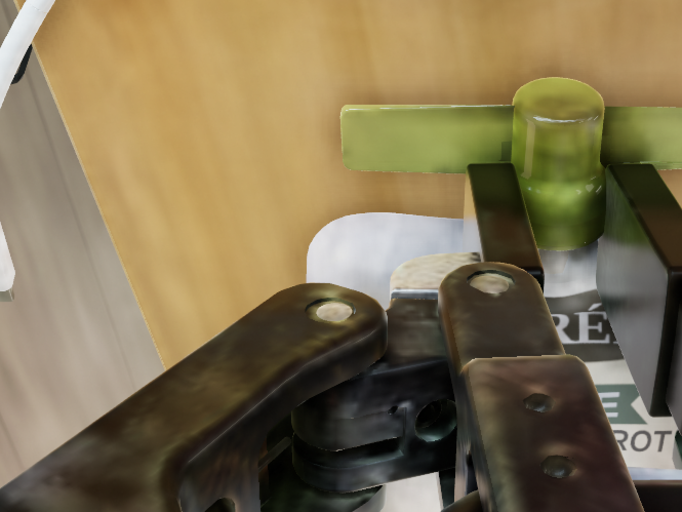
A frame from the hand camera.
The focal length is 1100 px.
Which is at a greater distance from the camera, pixel column 137, row 194 or pixel column 17, row 417?
A. pixel column 17, row 417
B. pixel column 137, row 194
-> A
Which is at a greater distance from the camera, pixel column 33, row 381 or pixel column 658, row 400?
A. pixel column 658, row 400
B. pixel column 33, row 381
-> B
Which is at a greater distance from the camera, pixel column 517, row 262 or pixel column 51, row 408?
A. pixel column 517, row 262
B. pixel column 51, row 408
-> B
distance camera pixel column 46, row 490
A. 0.09 m
B. 0.06 m
-> A
need distance pixel column 51, row 408 to pixel column 17, row 417
A. 0.07 m
B. 0.13 m
C. 0.05 m
D. 0.09 m
-> C
How far is pixel column 46, row 490 located from pixel column 658, row 400?
A. 0.08 m
B. 0.37 m
C. 0.17 m
-> A
